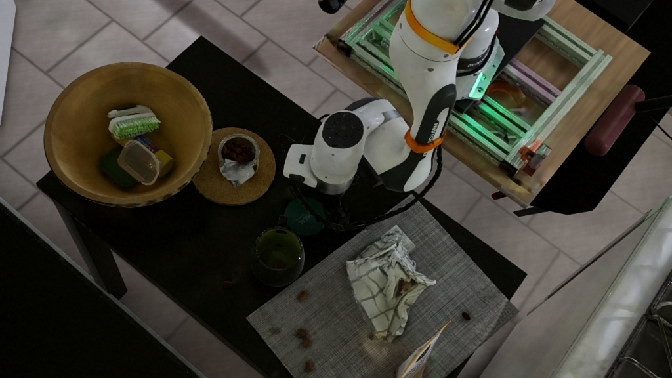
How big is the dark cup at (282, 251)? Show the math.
Physical size ~ 11.3 cm
Edge pixels: (257, 277), (298, 236)
Apparent size = sqrt((298 - 257)**2 + (277 - 236)**2) = 58 px
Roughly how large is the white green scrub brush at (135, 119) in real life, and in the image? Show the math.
Physical size ~ 10.0 cm
Edge pixels: (109, 125), (156, 116)
Apparent size = sqrt((156 - 109)**2 + (125 - 116)**2) = 48 px
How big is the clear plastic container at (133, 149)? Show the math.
Physical size ~ 8.7 cm
Edge pixels: (122, 148), (157, 176)
Apparent size = sqrt((157 - 122)**2 + (176 - 148)**2) = 45 px
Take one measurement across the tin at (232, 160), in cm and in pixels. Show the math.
Physical size ~ 8.0 cm
Edge pixels: (218, 160), (258, 160)
Apparent size = 258 - 218 = 40 px
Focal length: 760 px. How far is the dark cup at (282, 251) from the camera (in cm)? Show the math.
Distance = focal length * physical size / apparent size = 760 * 11.3 / 58 = 148.1 cm
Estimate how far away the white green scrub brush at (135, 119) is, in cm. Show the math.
Distance = focal length * physical size / apparent size = 760 * 10.0 / 48 = 158.3 cm
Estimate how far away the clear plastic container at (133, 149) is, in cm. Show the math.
Distance = focal length * physical size / apparent size = 760 * 8.7 / 45 = 146.9 cm
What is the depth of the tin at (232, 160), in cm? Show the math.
Distance = focal length * physical size / apparent size = 760 * 8.0 / 40 = 152.0 cm
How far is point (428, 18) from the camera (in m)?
1.098
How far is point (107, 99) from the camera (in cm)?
154.8
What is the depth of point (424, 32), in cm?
111.0
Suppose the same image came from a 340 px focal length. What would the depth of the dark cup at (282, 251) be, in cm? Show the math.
Distance = focal length * physical size / apparent size = 340 * 11.3 / 58 = 66.2 cm
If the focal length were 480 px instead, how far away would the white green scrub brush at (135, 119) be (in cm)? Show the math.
Distance = focal length * physical size / apparent size = 480 * 10.0 / 48 = 100.0 cm
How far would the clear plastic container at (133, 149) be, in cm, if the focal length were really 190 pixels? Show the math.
Distance = focal length * physical size / apparent size = 190 * 8.7 / 45 = 36.7 cm
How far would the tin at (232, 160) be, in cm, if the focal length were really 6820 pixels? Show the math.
Distance = focal length * physical size / apparent size = 6820 * 8.0 / 40 = 1364.0 cm
